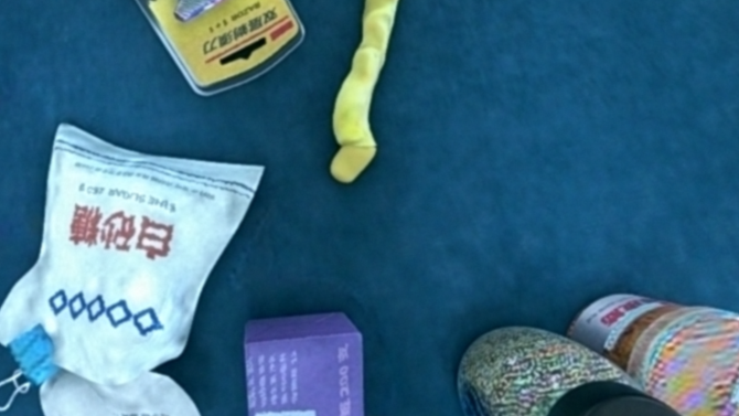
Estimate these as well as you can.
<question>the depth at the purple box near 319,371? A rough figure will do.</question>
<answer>Roughly 10 in.</answer>
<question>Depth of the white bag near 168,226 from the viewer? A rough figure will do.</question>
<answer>9 in.</answer>
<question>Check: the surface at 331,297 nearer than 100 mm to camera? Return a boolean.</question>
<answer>false</answer>
